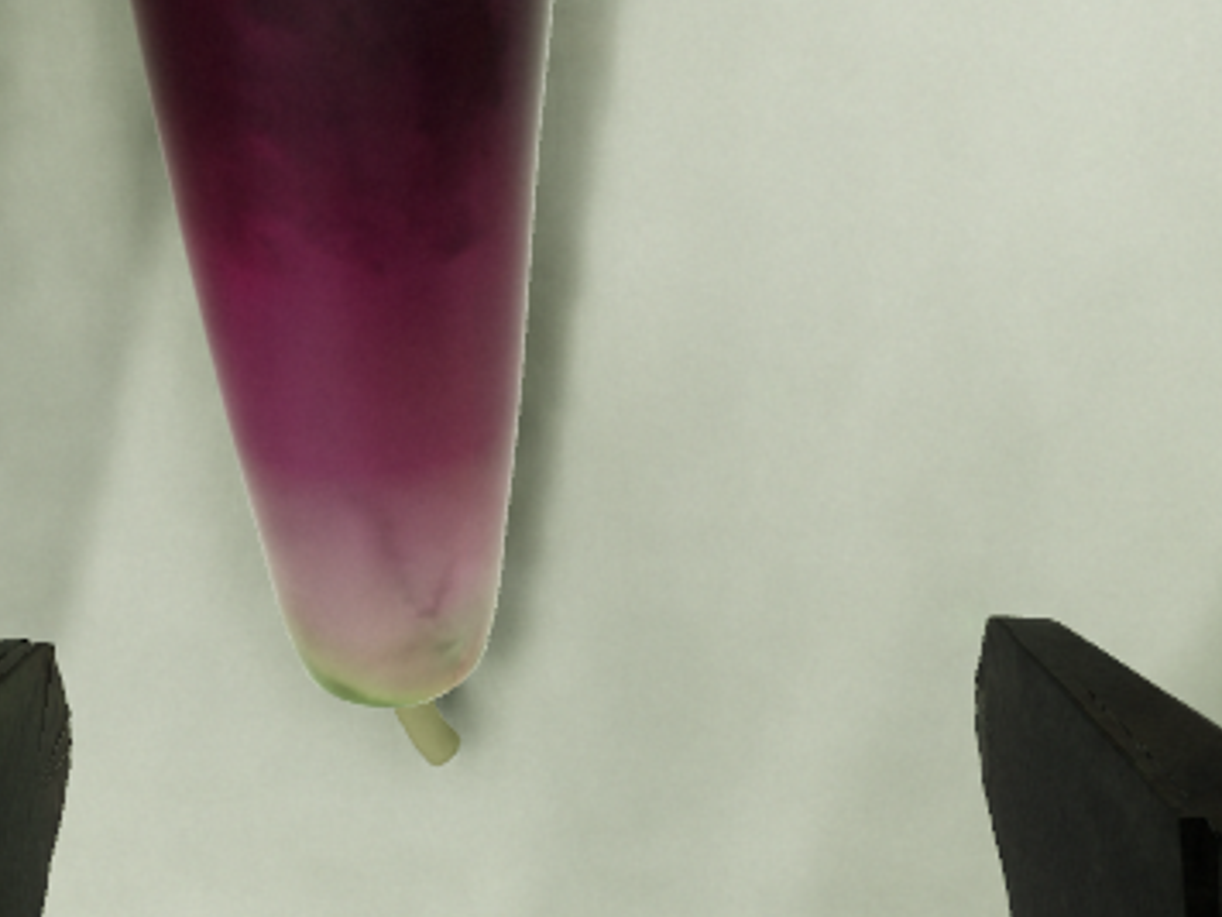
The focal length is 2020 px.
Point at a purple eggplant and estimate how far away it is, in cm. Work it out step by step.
Pixel: (389, 121)
Opposite edges: (147, 99), (541, 99)
Size in pixels = 541 - 147 = 394 px
True size ~ 4.1 cm
Distance from the camera = focal length * true size / size in pixels = 2020 * 4.1 / 394 = 21.0 cm
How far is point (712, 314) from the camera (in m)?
0.25
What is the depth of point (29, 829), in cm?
14.1
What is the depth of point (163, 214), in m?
0.25
